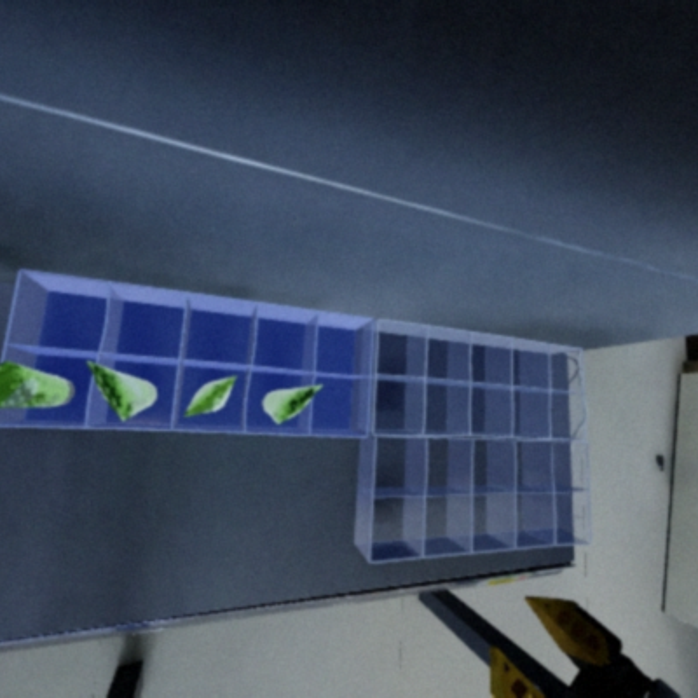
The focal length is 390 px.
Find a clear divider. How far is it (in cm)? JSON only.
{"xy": [452, 370], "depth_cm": 51.5}
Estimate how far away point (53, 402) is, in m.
0.330
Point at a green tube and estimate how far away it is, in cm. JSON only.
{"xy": [288, 409], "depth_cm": 30.6}
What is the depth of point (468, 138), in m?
0.147
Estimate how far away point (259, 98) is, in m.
0.132
